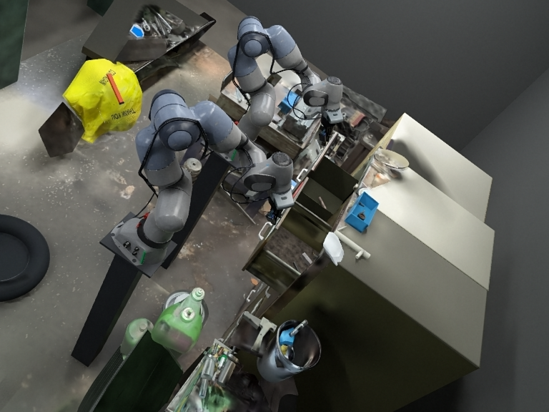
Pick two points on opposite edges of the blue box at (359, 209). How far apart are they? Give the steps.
True span ≈ 9.2 cm
Endpoints: (352, 206), (372, 217)
Span in pixels = √((372 - 352)² + (217 - 206)²) = 23 px
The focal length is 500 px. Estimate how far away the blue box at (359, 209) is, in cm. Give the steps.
Depth = focal length × true span / span in pixels = 500 × 9.2 / 23 = 200.0 cm
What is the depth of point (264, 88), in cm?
224.1
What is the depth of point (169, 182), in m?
1.58
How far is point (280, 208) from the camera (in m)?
1.79
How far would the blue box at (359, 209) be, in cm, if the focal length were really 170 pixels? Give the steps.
Depth = focal length × true span / span in pixels = 170 × 9.2 / 23 = 68.0 cm
